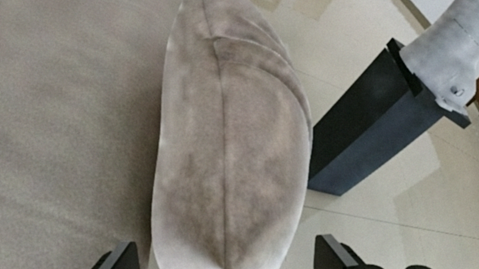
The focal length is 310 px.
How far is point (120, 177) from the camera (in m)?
0.238
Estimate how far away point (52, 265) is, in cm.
17.4
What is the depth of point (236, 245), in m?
0.106
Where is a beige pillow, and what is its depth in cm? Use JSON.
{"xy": [204, 220], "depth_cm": 11.5}
